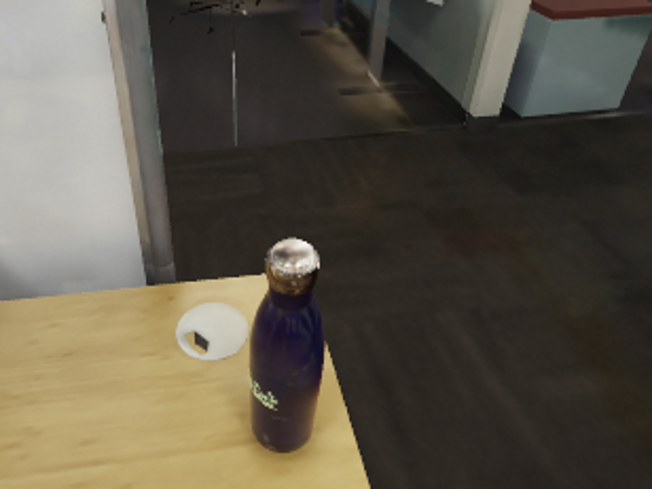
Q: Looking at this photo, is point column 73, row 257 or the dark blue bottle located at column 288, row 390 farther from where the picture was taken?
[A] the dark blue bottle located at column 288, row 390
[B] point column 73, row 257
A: B
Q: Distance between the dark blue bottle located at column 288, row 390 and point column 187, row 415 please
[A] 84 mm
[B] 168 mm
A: B
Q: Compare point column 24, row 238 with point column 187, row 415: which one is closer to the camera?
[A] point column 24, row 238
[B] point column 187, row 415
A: B
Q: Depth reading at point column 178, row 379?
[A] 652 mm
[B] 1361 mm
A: A
